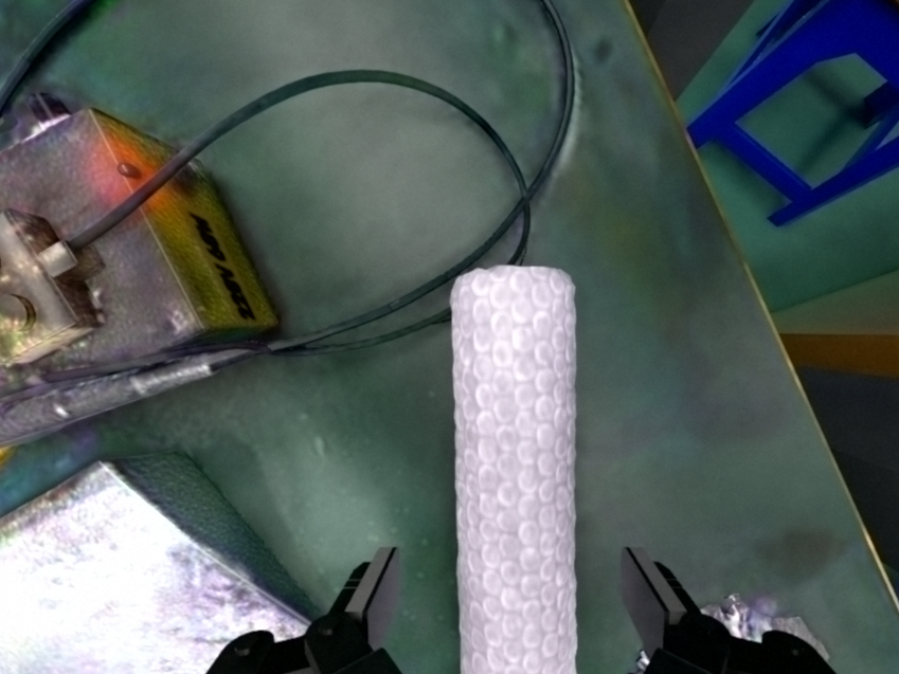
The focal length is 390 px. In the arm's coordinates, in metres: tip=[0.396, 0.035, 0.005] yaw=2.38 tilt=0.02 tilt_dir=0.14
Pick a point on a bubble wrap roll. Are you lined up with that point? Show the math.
Bubble wrap roll: pixel (506, 433)
Where the gripper would land: (507, 522)
Gap right in the image ≈ 0.000 m
Gap up in the image ≈ 0.044 m
Image right, in the arm's axes = (cos(yaw), sin(yaw)) = (cos(2.38), sin(2.38)) = (-0.724, 0.690)
Image up, in the arm's axes = (-sin(yaw), cos(yaw)) = (-0.690, -0.724)
Move = gap right * image right + gap up * image up = 0.000 * (-0.724, 0.690) + 0.044 * (-0.690, -0.724) = (-0.030, -0.032) m
Target = tip + move = (0.396, 0.035) + (-0.030, -0.032) = (0.366, 0.003) m
Length of the move = sqrt((-0.030)^2 + (-0.032)^2) = 0.044 m
Lined up (within 0.02 m)? 0.044 >= 0.02, so no
